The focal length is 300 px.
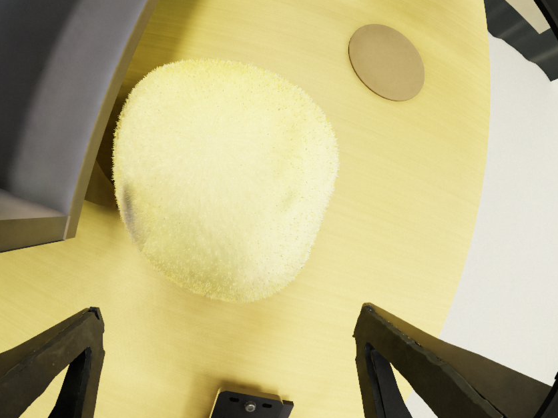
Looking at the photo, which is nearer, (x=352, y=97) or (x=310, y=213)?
(x=310, y=213)

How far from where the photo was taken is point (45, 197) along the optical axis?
0.472 ft

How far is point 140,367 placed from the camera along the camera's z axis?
0.917ft

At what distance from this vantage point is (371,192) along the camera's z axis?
312 mm

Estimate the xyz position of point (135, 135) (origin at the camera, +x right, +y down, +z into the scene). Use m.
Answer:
(-0.091, -0.049, 0.176)

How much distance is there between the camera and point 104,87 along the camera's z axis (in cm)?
14.9

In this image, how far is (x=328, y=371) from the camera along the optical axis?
0.309 m

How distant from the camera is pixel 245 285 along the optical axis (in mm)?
198

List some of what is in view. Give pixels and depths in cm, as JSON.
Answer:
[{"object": "pale yellow fluffy plush", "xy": [256, 195], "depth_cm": 17.7}, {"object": "brown round coaster", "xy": [391, 63], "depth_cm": 31.3}]

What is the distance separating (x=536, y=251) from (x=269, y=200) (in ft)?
5.965

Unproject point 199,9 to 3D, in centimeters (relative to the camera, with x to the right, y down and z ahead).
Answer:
(-8.1, -23.0, 28.6)

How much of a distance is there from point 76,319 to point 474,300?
154.0cm

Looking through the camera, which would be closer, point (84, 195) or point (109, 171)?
point (84, 195)

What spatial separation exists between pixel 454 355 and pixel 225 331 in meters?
0.270

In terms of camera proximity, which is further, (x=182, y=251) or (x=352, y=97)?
(x=352, y=97)

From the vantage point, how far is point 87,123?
0.148 meters

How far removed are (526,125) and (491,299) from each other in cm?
92.4

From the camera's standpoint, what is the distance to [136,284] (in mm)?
279
